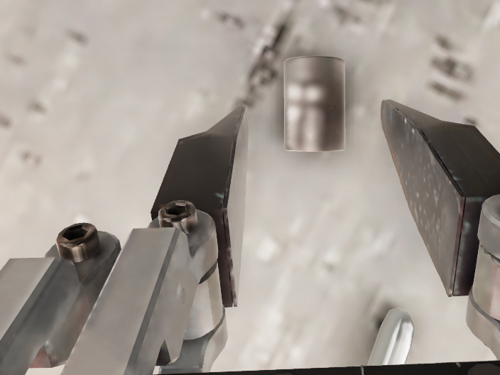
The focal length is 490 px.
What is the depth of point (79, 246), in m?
0.063
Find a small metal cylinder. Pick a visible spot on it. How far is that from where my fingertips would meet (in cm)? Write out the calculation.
Where the fingertips would meet: at (314, 112), depth ≈ 13.6 cm
Small metal cylinder: at (302, 120), depth ≈ 13.0 cm
Ahead = object depth - fingertip depth = 13.0 - 13.6 = -0.6 cm
Right of the fingertips ≈ -0.3 cm
Down from the fingertips ≈ 0.2 cm
Straight-line distance = √(ahead² + right² + down²) = √((-0.6)² + (-0.3)² + 0.2²) = 0.7 cm
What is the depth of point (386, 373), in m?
0.047
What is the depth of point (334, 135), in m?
0.131
